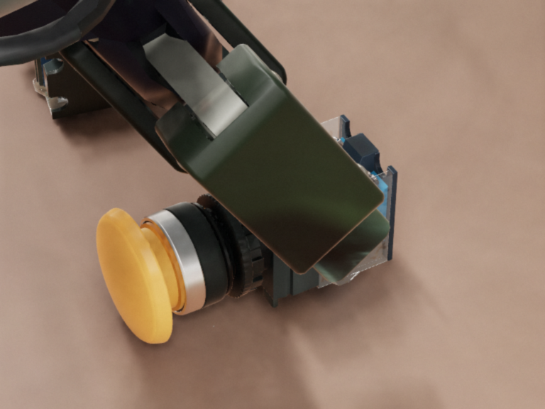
**What's the spatial distance between the spot at pixel 69,246 and the spot at pixel 56,304? Measure in centimetres.**
2.3 cm

**How far apart are the spot at pixel 516,44 and the spot at pixel 199,316 in real space, point to point? Measure in centimetres.**
15.7 cm

**Distance from camera to the spot at pixel 516,44 minus distance to the spot at pixel 199,316: what is it? Measure in centimetres.**
8.7 cm

**in the picture how much farther away the spot at pixel 56,304 is than the spot at pixel 311,148
Measure in centimetres.**
12.9 cm

